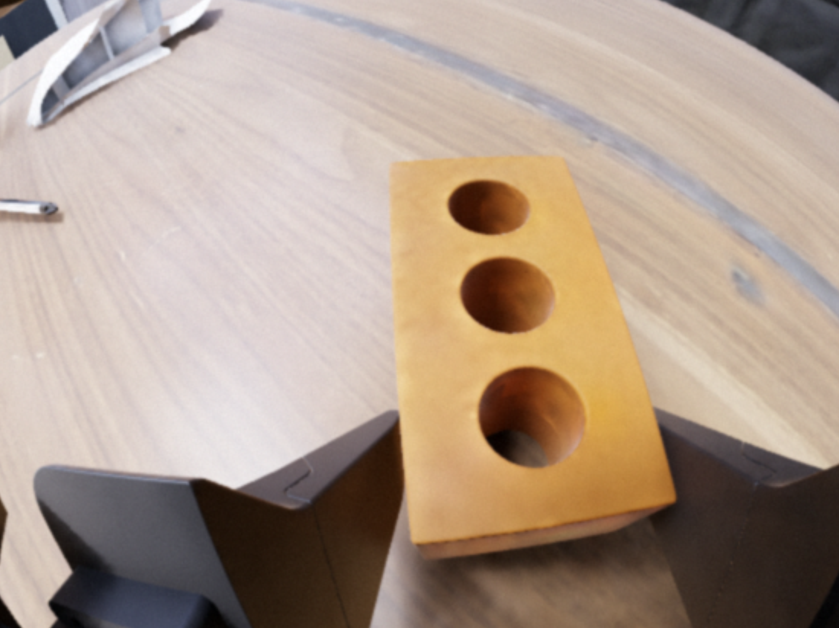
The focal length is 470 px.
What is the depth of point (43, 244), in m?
0.15
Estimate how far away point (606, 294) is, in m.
0.10
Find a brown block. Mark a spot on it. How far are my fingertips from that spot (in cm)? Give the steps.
Where the fingertips would meet: pixel (509, 429), depth ≈ 11.1 cm
Brown block: pixel (511, 238), depth ≈ 10.7 cm
Forward = object depth - fingertip depth = 10.7 - 11.1 = -0.4 cm
Right of the fingertips ≈ 0.0 cm
Down from the fingertips ≈ -4.5 cm
Distance = sqrt(forward^2 + right^2 + down^2) = sqrt((-0.4)^2 + 0.0^2 + (-4.5)^2) = 4.5 cm
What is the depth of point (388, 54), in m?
0.22
